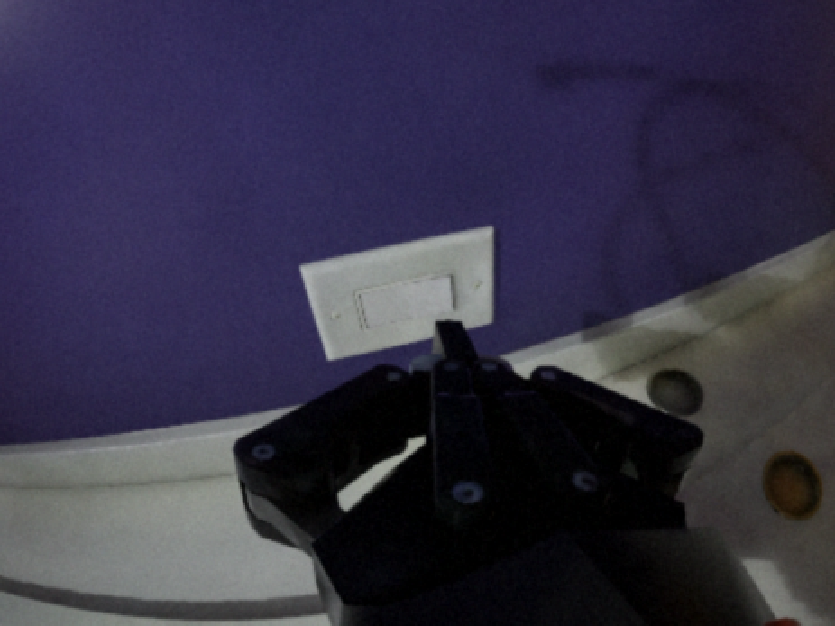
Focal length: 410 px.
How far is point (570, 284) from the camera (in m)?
0.30
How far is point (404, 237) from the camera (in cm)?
25.4
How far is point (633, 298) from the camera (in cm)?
33.0
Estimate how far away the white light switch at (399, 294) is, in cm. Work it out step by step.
Real span ≈ 12.2 cm
Edges: (314, 313), (494, 273)
Span in the image = √((494 - 314)² + (313 - 273)²) = 184 px
Distance = focal length · real span / span in the image = 410 · 12.2 / 184 = 27.2 cm
